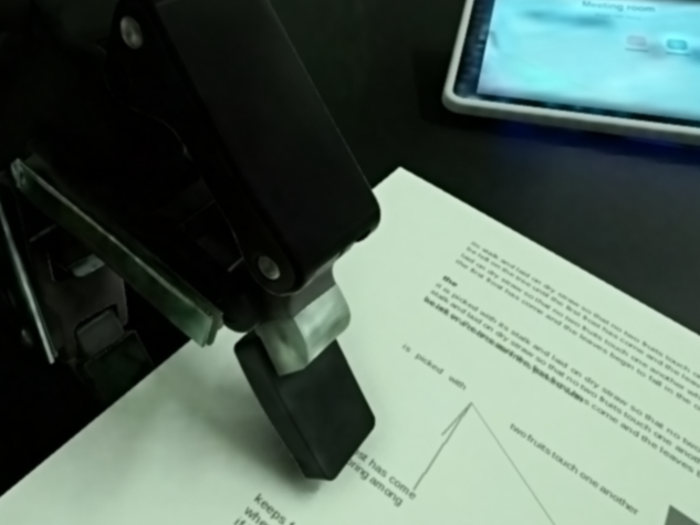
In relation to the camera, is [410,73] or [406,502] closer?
[406,502]

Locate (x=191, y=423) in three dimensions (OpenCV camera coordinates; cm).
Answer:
(-3.7, 3.8, 14.2)

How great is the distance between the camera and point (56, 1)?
0.118 metres

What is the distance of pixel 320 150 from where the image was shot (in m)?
0.115

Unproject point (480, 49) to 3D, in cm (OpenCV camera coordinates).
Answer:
(10.0, -17.2, 52.5)

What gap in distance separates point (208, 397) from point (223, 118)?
0.075m

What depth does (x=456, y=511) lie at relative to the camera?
0.490ft

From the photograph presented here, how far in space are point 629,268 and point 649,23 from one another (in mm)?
270

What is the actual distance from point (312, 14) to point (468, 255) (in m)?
0.577

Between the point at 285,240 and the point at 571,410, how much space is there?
0.369 feet

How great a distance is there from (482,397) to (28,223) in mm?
129

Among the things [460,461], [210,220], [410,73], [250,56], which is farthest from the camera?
[410,73]

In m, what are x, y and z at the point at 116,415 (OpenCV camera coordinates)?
(-0.054, 0.035, 0.138)

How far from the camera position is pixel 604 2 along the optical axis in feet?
1.837

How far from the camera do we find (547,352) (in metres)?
0.196

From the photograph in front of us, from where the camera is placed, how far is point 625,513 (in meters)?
0.164

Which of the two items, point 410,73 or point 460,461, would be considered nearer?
point 460,461

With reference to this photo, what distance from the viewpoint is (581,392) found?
0.617 feet

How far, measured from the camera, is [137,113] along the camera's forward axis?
0.412ft

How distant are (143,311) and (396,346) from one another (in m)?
0.119

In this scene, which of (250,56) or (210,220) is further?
(210,220)

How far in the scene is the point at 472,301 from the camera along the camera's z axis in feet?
0.663

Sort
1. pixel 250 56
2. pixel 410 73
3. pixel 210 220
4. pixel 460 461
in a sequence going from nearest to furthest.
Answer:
pixel 250 56
pixel 210 220
pixel 460 461
pixel 410 73
